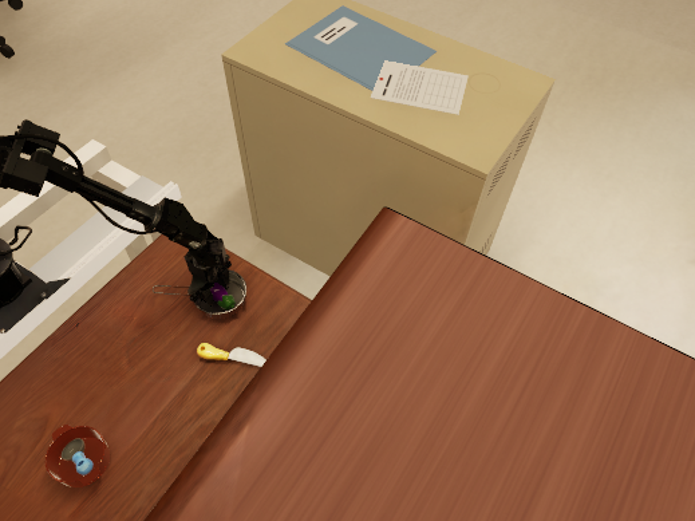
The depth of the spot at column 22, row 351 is 1.85 metres.
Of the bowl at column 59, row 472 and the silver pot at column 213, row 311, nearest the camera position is the bowl.
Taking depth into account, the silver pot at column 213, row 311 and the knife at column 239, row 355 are 0.11 metres apart.
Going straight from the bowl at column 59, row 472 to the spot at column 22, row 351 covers 1.03 metres.
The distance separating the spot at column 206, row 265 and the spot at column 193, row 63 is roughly 1.89 metres.
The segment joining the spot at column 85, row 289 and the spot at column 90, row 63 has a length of 1.18 metres.
